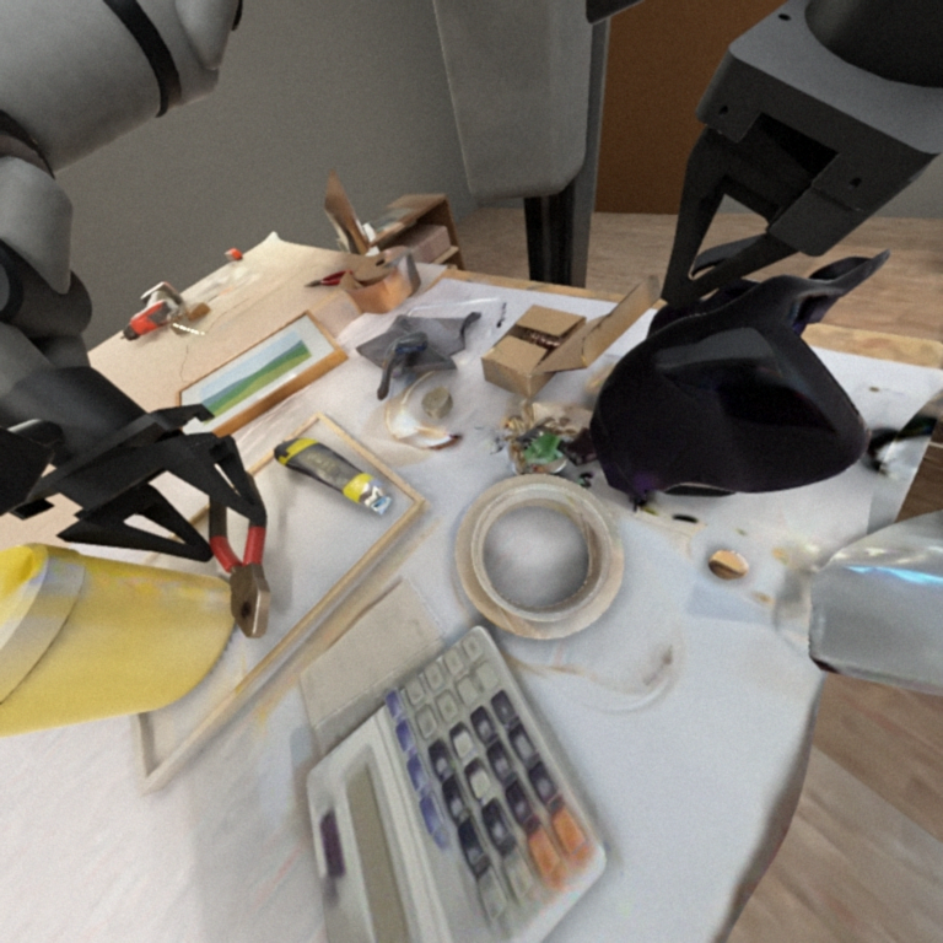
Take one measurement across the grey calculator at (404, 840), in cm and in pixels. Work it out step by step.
Physical size ≈ 13.3 cm
Edge pixels: (320, 887), (557, 757)
Apparent size = √((557 − 320)² + (887 − 757)²) = 270 px
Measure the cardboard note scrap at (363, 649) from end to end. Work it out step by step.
Physical size ≈ 10.4 cm
Edge pixels: (302, 693), (425, 606)
Apparent size = √((425 − 302)² + (693 − 606)²) = 151 px
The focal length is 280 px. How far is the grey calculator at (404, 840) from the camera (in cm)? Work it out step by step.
Distance = focal length × physical size ÷ apparent size = 280 × 13.3 ÷ 270 = 13.8 cm
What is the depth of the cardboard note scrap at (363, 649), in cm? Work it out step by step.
Distance = focal length × physical size ÷ apparent size = 280 × 10.4 ÷ 151 = 19.3 cm
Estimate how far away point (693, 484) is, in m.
0.17
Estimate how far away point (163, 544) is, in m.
0.21
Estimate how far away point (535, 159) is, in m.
0.39
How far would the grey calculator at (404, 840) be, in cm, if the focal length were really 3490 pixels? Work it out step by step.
Distance = focal length × physical size ÷ apparent size = 3490 × 13.3 ÷ 270 = 171.9 cm
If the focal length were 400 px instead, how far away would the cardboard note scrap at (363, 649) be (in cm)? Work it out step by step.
Distance = focal length × physical size ÷ apparent size = 400 × 10.4 ÷ 151 = 27.5 cm
